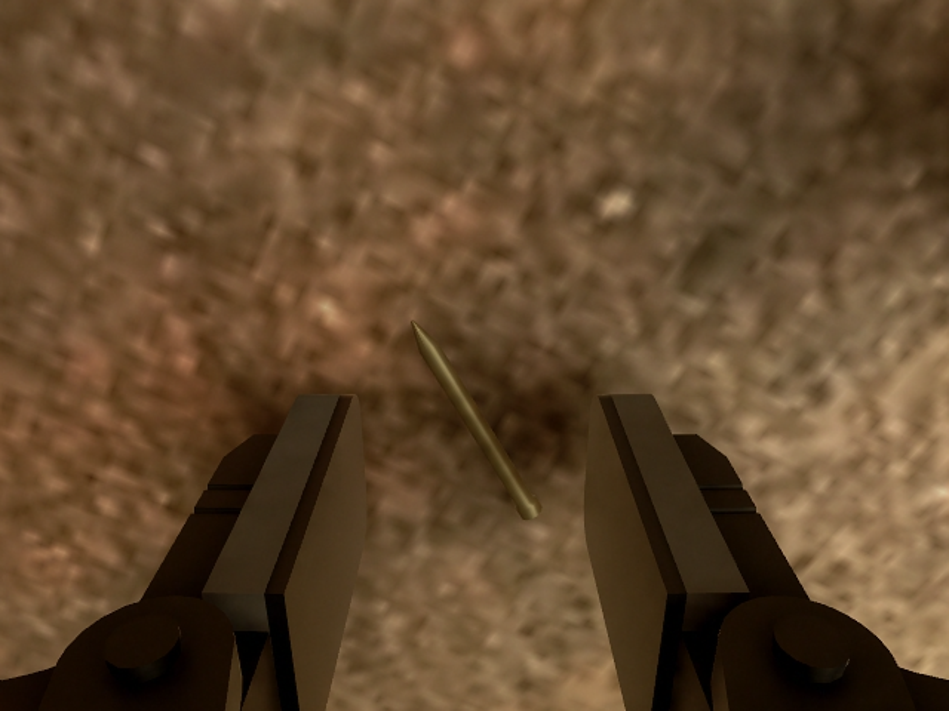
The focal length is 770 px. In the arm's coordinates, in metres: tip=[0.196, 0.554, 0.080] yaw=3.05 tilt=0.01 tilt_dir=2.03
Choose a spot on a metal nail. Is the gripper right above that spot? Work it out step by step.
Metal nail: at (494, 451)
Spot straight below the gripper: (475, 437)
Error right in the picture ≈ 0.002 m
Error up in the picture ≈ -0.003 m
Picture right, in the arm's axes = (cos(yaw), sin(yaw)) = (cos(3.05), sin(3.05)) = (-0.996, 0.091)
Picture up, in the arm's axes = (-sin(yaw), cos(yaw)) = (-0.091, -0.996)
Move = error right × picture right + error up × picture up = 0.002 × (-0.996, 0.091) + (-0.003) × (-0.091, -0.996) = (-0.002, 0.003) m
New position = tip + move = (0.196, 0.554) + (-0.002, 0.003) = (0.194, 0.557) m
Distance to move = √((-0.002)² + 0.003²) = 0.004 m
Lined up (within 0.02 m)? 0.004 < 0.02, so yes
